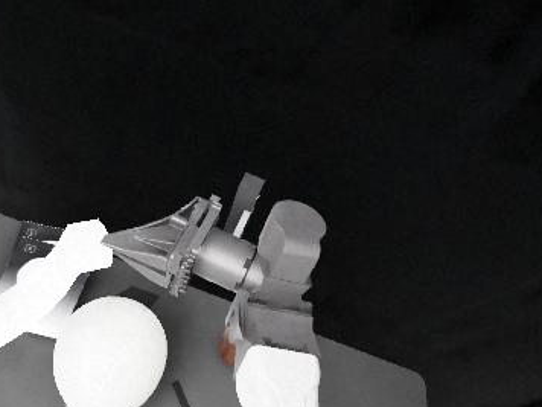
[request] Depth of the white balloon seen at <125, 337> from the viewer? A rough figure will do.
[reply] Depth: 61 cm.
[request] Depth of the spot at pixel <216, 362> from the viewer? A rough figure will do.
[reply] Depth: 80 cm.
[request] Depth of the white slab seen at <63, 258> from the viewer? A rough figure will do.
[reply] Depth: 47 cm.
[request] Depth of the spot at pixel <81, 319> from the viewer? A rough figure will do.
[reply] Depth: 62 cm.
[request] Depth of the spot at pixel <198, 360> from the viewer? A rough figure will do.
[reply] Depth: 79 cm.
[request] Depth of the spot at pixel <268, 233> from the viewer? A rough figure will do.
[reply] Depth: 45 cm.
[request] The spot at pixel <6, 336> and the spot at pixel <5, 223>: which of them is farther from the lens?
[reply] The spot at pixel <5, 223> is further away.
